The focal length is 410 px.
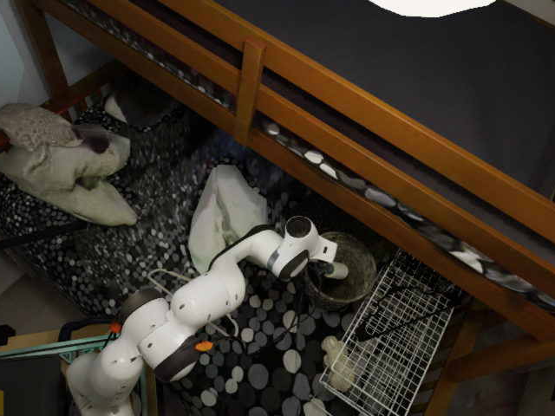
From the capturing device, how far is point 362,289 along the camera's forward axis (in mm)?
1602

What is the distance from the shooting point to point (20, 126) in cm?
167.2

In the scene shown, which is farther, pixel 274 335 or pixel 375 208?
pixel 274 335

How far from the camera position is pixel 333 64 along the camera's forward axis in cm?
114.0

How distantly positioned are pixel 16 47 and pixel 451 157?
70.63 inches

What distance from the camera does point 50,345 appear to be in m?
1.42

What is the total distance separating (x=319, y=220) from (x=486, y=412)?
1.60m

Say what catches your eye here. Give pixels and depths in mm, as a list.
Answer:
- black clothes hanger [456, 301]: 1427 mm

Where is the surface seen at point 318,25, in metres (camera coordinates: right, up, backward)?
(0.122, 0.541, -1.213)

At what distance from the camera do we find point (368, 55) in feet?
3.88

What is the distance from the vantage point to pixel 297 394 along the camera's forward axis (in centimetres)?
152.1

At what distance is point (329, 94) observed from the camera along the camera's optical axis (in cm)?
95.5

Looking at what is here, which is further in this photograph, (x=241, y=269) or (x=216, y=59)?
(x=241, y=269)

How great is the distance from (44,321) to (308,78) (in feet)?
6.80

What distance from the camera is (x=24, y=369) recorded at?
1241mm

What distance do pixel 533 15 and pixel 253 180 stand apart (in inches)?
50.51

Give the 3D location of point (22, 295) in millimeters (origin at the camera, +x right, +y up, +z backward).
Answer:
(-1436, -496, -2269)

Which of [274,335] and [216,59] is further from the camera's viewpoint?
[274,335]
